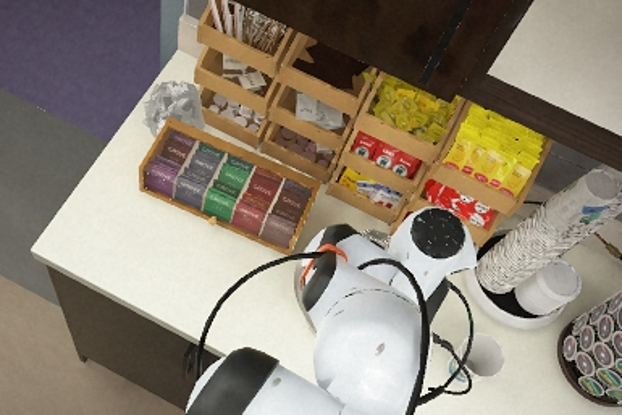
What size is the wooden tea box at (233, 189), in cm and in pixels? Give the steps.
Physical size ≈ 34.6 cm
Edges: (147, 152), (305, 220)
Size in pixels = √((305 - 147)² + (220 - 152)²) = 172 px
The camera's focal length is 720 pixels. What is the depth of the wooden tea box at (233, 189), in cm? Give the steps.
Distance = focal length · physical size / size in pixels = 720 · 34.6 / 172 = 144.8 cm
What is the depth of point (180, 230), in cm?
149.8
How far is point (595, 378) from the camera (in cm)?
138.0
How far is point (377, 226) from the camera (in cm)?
155.5
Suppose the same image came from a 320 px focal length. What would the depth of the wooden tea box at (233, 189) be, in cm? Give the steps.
Distance = focal length · physical size / size in pixels = 320 · 34.6 / 172 = 64.4 cm
